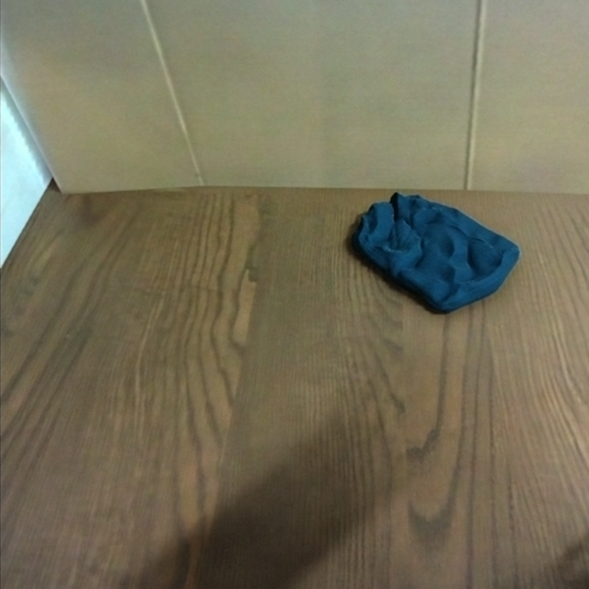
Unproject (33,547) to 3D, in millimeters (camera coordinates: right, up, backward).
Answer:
(-243, -235, -564)

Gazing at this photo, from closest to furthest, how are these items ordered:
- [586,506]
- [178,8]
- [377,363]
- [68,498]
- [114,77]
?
1. [586,506]
2. [68,498]
3. [377,363]
4. [178,8]
5. [114,77]

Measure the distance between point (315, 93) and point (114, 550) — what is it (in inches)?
22.53

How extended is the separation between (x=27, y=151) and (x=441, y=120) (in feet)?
1.91

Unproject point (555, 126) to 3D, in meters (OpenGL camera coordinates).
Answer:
(0.328, 0.211, -0.762)

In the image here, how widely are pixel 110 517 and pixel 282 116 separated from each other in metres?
0.53

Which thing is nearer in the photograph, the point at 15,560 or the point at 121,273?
the point at 15,560

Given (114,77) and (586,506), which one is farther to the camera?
(114,77)

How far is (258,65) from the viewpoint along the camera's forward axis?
29.87 inches

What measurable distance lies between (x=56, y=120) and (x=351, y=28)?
411 mm

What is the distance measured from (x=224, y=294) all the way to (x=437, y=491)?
13.52 inches

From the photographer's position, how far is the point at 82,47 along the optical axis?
0.75 metres

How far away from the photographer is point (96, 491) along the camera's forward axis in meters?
0.60

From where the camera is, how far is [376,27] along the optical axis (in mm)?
704

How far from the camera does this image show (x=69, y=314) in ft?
2.47

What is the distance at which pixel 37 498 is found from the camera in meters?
0.60

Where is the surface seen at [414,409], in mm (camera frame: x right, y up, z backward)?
(125, -120, -629)

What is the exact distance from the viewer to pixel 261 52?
2.449 ft

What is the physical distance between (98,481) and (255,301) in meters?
0.27

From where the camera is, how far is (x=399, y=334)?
0.69 meters

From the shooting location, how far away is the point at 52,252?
32.70 inches

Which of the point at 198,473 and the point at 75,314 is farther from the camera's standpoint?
the point at 75,314

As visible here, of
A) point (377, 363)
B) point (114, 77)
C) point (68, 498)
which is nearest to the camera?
point (68, 498)
